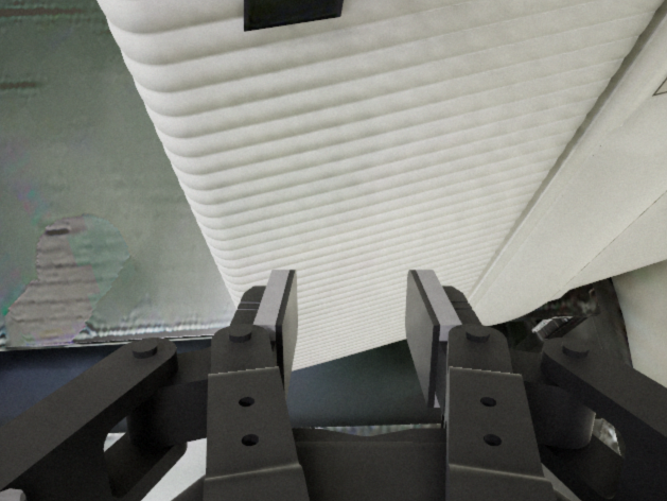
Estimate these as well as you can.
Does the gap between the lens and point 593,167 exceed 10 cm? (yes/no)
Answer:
Yes.
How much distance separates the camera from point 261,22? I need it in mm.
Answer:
Depth: 101 mm.
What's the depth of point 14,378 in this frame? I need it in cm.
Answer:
I'd say 55.5 cm.
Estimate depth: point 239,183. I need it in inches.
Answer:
It's about 5.8 in away.
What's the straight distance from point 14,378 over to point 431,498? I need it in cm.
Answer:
60.4 cm or so.
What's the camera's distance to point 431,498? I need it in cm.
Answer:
That's 7.2 cm.
